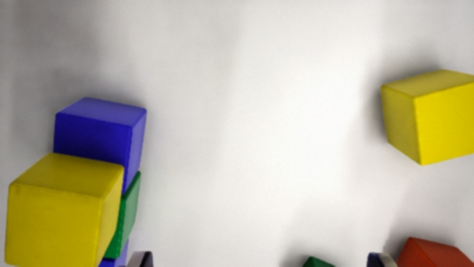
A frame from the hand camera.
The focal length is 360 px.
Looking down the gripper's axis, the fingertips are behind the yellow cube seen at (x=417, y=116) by 4 in.
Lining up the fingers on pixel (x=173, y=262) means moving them 3 in left and 4 in down.
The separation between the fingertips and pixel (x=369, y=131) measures 7 in.
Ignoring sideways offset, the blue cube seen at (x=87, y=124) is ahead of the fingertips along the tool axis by 3 in.
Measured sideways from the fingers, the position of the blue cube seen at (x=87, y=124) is 4 in left.
